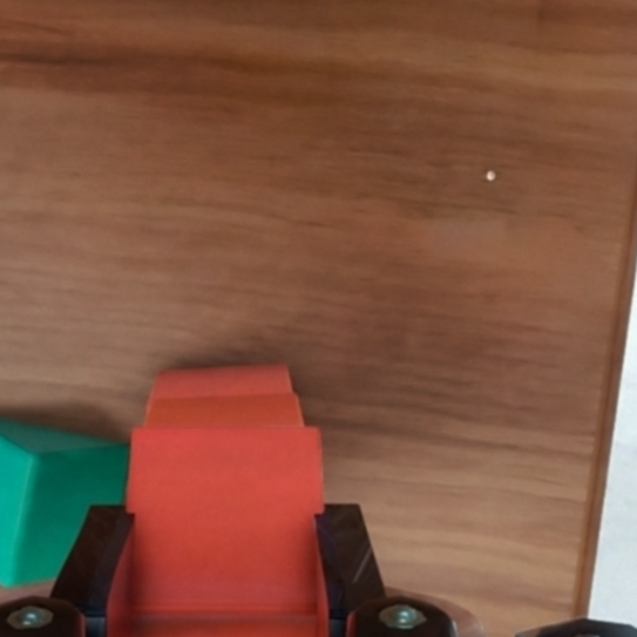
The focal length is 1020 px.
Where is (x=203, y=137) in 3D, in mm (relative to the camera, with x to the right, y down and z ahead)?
(-25, -40, 223)

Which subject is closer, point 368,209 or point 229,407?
point 229,407

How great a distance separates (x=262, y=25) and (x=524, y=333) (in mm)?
91

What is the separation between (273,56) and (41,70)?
0.168ft

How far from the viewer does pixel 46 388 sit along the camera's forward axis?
0.753 ft

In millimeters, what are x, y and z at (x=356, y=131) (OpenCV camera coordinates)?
(8, -41, 225)

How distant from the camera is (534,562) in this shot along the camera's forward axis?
24.6 cm

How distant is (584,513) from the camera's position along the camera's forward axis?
245 mm

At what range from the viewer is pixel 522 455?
0.792 feet

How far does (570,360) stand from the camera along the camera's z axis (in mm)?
238

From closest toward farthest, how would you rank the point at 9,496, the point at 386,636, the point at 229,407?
the point at 386,636 < the point at 229,407 < the point at 9,496

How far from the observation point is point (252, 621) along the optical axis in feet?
0.483

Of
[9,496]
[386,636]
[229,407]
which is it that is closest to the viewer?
[386,636]

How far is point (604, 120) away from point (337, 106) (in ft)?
0.195

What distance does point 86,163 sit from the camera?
8.72 inches

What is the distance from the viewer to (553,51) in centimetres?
22.6

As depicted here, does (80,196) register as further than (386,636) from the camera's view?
Yes

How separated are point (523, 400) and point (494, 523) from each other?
0.029 m

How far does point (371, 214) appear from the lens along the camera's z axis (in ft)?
0.750

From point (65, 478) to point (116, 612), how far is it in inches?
3.59

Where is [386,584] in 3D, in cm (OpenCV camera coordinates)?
(1.5, 6.1, 24.4)

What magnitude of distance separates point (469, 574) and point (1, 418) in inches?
4.45
